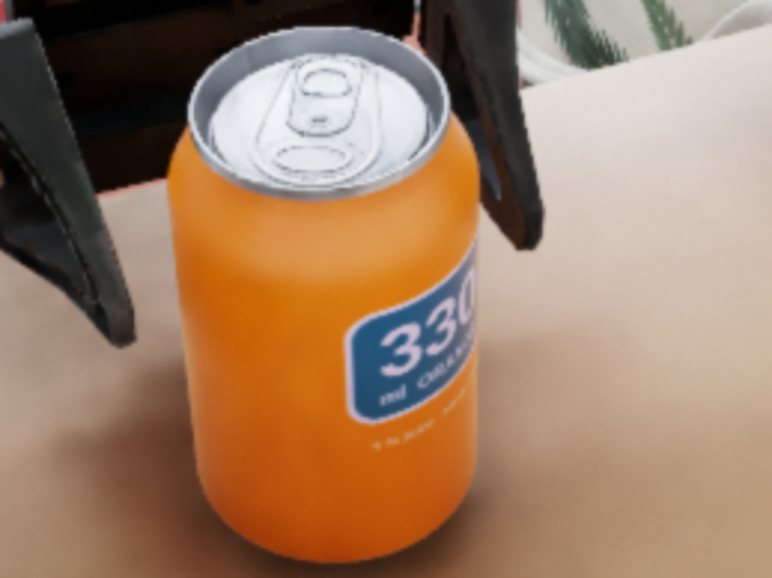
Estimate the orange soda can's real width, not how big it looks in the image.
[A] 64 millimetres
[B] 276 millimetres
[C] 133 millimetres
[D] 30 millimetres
A

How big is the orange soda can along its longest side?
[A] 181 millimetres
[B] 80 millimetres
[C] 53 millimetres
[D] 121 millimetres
D

